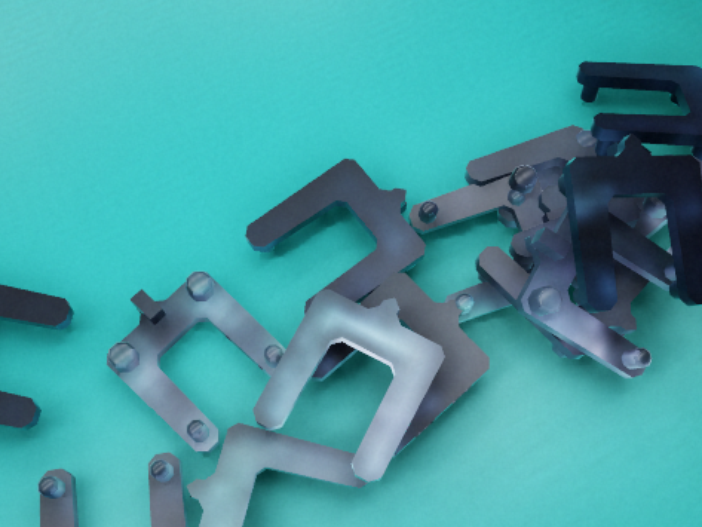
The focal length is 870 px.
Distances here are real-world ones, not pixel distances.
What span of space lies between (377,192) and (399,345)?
0.098 ft

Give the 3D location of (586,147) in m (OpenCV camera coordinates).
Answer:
(0.042, -0.021, 0.153)

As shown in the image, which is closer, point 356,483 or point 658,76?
point 356,483

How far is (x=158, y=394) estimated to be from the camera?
0.141 meters

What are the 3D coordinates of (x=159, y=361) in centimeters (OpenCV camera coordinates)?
(-3.2, 1.6, 14.5)

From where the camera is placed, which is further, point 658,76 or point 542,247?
point 658,76

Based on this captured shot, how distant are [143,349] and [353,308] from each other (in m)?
0.036

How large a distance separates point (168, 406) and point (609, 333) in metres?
0.072

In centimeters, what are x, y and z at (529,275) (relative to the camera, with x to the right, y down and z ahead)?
(2.9, 0.2, 14.3)

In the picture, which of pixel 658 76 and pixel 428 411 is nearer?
pixel 428 411

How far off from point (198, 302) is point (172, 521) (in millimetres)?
36

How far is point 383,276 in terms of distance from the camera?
0.474 feet

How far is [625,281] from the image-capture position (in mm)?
144

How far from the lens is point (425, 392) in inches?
5.16

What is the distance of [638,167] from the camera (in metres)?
0.132

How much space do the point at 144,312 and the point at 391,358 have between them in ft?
0.136

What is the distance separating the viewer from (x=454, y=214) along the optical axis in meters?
0.150

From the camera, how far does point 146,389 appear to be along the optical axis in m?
0.141

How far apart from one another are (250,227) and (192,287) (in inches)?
0.55

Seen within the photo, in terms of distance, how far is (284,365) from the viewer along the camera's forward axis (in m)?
0.132

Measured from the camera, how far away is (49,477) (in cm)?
13.2
